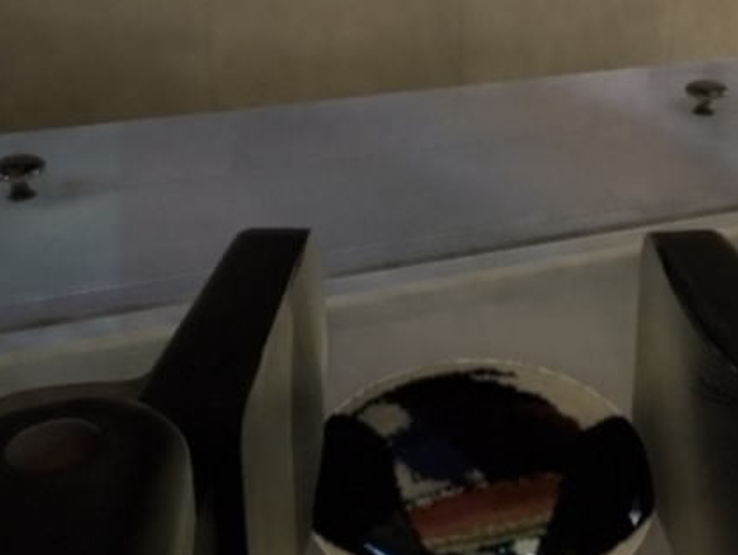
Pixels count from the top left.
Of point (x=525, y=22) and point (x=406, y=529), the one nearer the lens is point (x=406, y=529).
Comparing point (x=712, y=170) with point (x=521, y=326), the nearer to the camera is point (x=521, y=326).
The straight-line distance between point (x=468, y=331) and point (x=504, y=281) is 0.7 inches.
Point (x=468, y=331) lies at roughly 5.7 inches from the camera.
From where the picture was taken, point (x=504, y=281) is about 6.3 inches away.
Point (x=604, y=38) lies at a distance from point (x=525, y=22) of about 3.5 inches.
